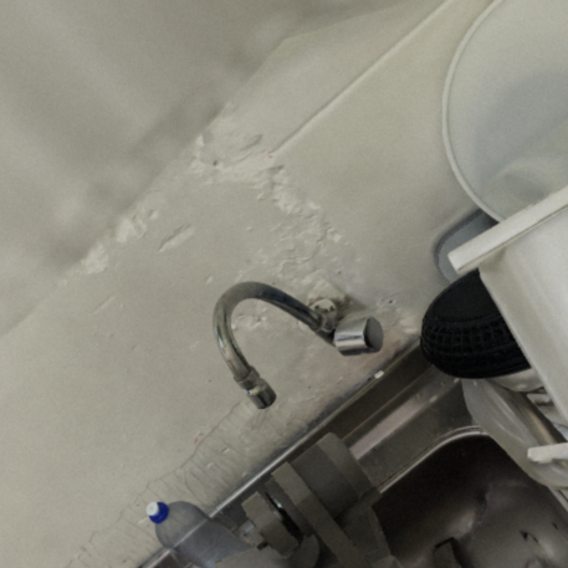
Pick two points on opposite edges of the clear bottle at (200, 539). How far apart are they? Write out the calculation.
Real size ≈ 5.8 cm
Edge pixels: (186, 560), (214, 520)
Size in pixels = √((214 - 186)² + (560 - 520)²) = 49 px
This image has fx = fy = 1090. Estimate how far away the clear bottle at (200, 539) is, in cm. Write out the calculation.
Depth = focal length · real size / size in pixels = 1090 · 5.8 / 49 = 129.0 cm
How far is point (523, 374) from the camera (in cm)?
117.6
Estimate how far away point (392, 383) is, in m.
1.390
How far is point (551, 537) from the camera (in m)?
1.339
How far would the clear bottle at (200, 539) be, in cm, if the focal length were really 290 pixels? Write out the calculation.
Depth = focal length · real size / size in pixels = 290 · 5.8 / 49 = 34.3 cm
